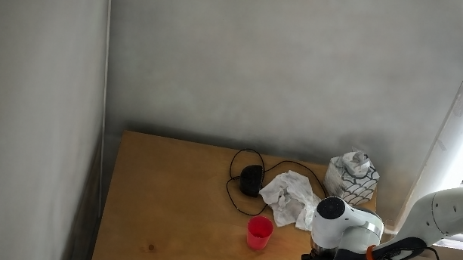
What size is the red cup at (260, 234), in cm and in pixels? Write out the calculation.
Actual size ≈ 9.7 cm
Edges: (260, 216), (260, 249)
Apparent size = 249 - 216 = 33 px
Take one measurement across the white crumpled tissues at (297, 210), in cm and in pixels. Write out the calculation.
Actual size ≈ 19.7 cm
Edges: (277, 175), (309, 230)
Apparent size = sqrt((309 - 277)^2 + (230 - 175)^2) = 64 px
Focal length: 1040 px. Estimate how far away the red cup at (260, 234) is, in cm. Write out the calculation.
Distance = focal length * actual size / apparent size = 1040 * 9.7 / 33 = 305.7 cm
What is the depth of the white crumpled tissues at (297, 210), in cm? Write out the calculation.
Distance = focal length * actual size / apparent size = 1040 * 19.7 / 64 = 320.1 cm
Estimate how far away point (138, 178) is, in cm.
311.3
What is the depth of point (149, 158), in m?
3.16
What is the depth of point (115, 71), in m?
3.07
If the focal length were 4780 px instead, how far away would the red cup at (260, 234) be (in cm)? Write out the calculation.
Distance = focal length * actual size / apparent size = 4780 * 9.7 / 33 = 1405.0 cm
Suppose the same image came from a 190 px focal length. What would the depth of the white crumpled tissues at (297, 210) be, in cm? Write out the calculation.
Distance = focal length * actual size / apparent size = 190 * 19.7 / 64 = 58.5 cm
